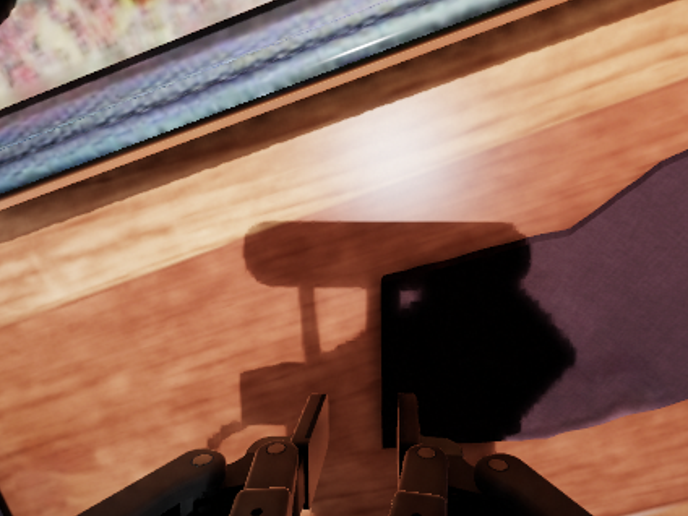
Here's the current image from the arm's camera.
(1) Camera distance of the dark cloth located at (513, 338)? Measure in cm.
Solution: The image puts the dark cloth located at (513, 338) at a depth of 19.6 cm.
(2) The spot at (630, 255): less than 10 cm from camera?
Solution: Nope
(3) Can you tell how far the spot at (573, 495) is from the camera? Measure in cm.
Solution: The depth at the spot at (573, 495) is 20.9 cm.
